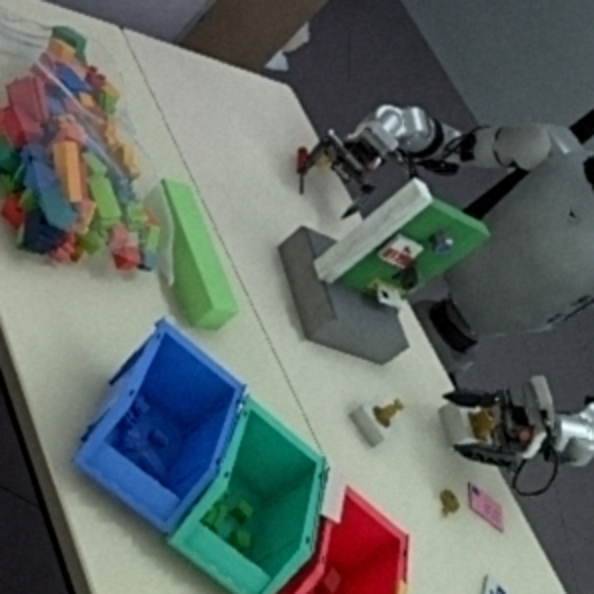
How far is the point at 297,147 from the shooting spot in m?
1.54

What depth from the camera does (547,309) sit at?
4.833 feet

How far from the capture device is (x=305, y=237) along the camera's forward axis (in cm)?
126.6

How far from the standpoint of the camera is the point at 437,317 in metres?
1.62

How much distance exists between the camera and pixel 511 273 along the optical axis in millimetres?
1493

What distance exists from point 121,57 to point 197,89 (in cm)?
14.2

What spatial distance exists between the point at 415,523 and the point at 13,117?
0.66 m

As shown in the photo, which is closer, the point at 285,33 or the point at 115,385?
the point at 115,385

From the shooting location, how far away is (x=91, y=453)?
794mm

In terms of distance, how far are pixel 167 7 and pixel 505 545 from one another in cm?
92.2

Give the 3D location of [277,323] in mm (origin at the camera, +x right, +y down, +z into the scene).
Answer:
(-26, 33, 1191)

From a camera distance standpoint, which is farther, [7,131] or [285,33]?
[285,33]

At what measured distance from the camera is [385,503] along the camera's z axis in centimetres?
113.0

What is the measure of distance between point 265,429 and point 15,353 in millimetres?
251

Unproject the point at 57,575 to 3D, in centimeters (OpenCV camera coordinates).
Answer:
(-42.8, 49.7, 165.1)

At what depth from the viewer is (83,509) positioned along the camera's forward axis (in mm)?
798
